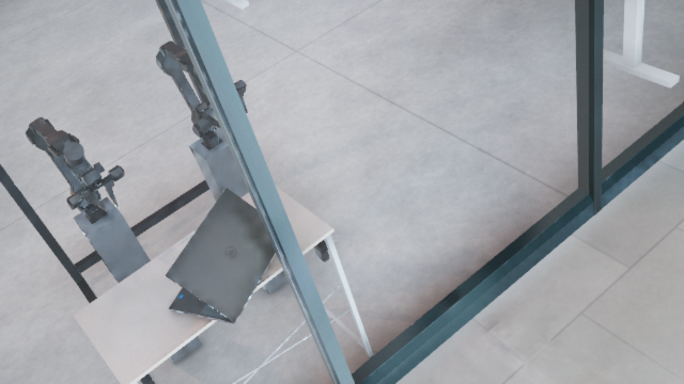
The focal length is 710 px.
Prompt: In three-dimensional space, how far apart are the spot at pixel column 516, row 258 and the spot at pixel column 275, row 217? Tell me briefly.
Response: Approximately 4.3 ft.

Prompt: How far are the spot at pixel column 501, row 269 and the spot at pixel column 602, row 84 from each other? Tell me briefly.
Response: Roughly 2.6 ft in a straight line.

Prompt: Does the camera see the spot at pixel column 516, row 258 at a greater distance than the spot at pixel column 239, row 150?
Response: Yes

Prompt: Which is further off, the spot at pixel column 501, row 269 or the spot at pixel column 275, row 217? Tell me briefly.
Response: The spot at pixel column 501, row 269 is deeper.

